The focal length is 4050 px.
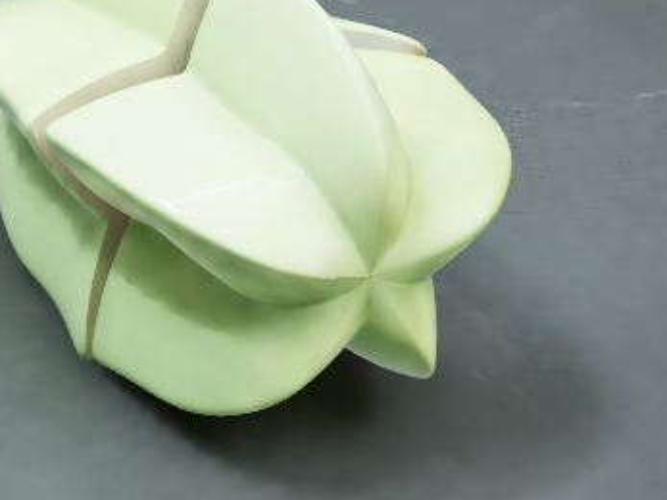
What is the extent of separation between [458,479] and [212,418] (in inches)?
1.07

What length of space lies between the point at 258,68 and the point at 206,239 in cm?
2.2

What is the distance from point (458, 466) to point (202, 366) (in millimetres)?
32

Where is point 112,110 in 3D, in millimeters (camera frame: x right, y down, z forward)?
(-23, -15, 423)

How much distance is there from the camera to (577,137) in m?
0.498

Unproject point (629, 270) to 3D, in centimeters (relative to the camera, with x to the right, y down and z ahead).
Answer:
(3.4, 0.2, 47.4)

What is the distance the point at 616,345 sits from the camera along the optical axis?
46.0 centimetres

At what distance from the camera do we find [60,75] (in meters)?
0.429

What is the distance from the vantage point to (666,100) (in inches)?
20.03

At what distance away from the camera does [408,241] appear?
0.419 m

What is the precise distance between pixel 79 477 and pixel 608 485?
58mm

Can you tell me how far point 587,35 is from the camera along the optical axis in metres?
0.520

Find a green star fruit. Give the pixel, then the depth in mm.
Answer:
[258,285], 413 mm

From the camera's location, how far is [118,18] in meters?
0.439

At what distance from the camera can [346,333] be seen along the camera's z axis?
0.419 m
